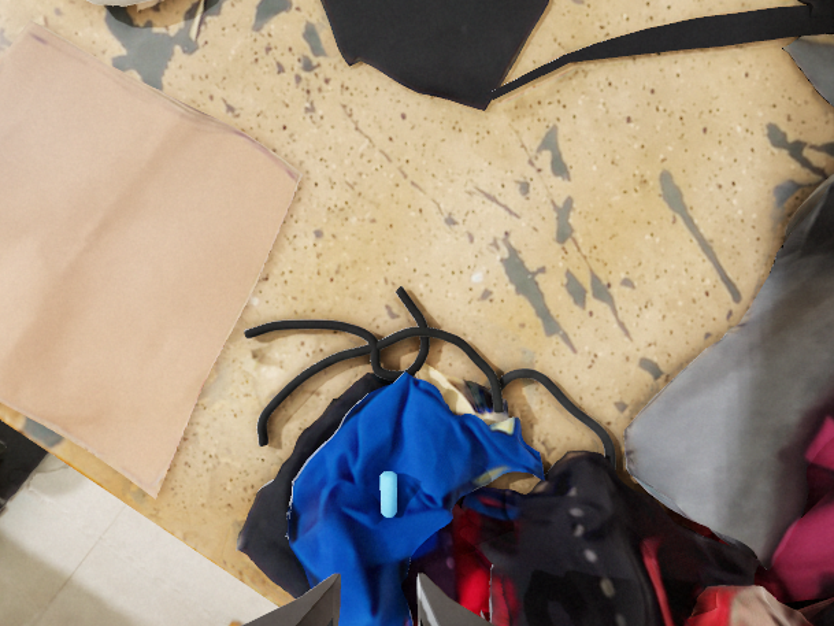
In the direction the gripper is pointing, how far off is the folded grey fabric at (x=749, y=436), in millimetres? 58 millimetres
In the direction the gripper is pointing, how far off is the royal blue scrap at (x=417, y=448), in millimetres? 81 millimetres
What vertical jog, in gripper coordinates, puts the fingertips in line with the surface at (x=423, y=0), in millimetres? 318 millimetres up
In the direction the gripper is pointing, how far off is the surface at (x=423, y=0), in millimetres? 51 millimetres
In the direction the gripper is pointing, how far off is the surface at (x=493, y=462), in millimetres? 99 millimetres
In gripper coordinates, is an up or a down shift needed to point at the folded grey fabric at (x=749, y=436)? up
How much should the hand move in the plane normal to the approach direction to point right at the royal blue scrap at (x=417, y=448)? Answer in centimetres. 2.0 centimetres to the right; 3.0 centimetres up
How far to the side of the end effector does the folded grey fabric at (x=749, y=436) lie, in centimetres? 21.1 centimetres to the right
